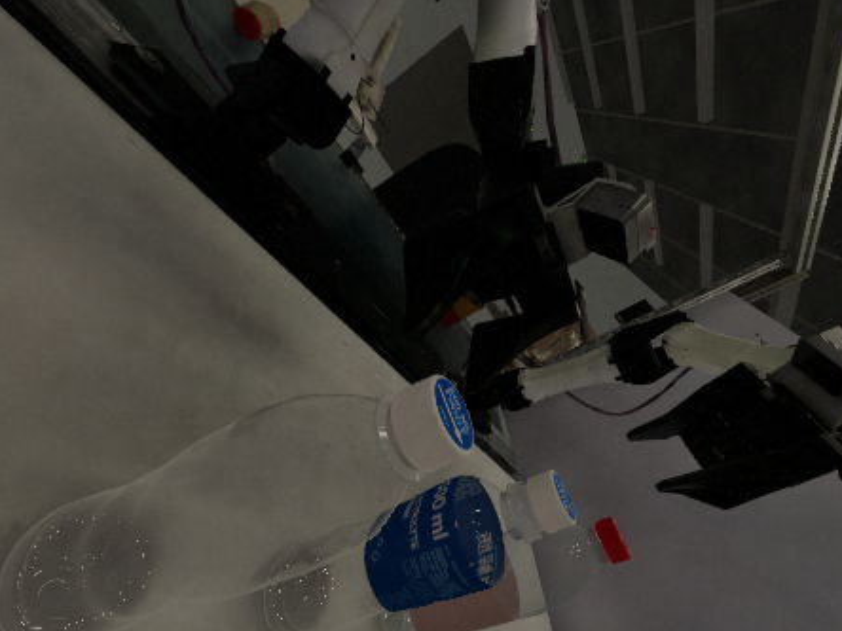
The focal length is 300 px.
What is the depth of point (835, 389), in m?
0.235
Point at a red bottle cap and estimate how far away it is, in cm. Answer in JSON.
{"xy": [613, 539], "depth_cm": 24.1}
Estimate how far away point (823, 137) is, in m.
0.652
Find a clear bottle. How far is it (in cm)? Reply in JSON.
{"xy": [300, 450], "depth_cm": 9.2}
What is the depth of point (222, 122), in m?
0.334
